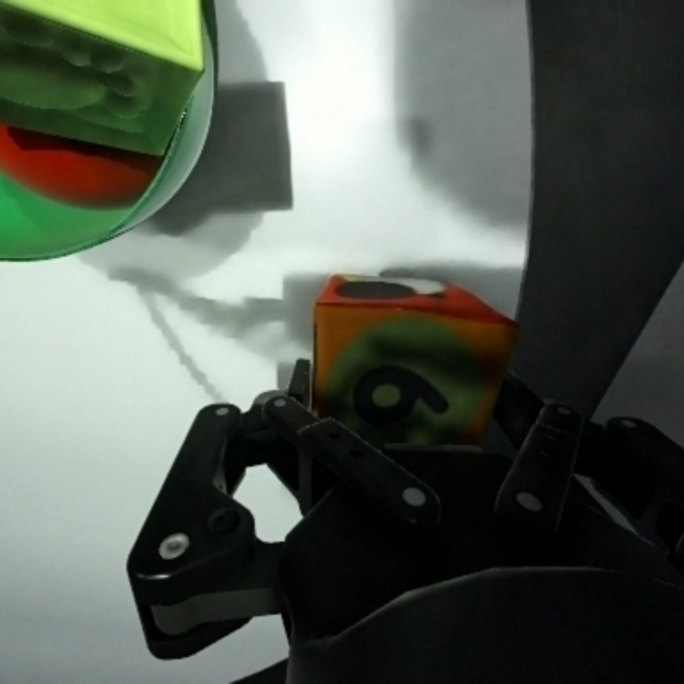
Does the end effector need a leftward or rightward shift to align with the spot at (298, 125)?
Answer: Left
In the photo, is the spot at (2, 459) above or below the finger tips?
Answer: Below
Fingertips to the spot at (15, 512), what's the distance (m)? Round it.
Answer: 0.34 m
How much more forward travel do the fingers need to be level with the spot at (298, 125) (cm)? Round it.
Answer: 4 cm
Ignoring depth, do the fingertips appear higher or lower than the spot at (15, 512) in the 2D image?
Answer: Higher
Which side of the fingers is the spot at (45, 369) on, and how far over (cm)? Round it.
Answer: Left by 23 cm
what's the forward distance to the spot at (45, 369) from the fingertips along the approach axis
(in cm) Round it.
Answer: 4 cm
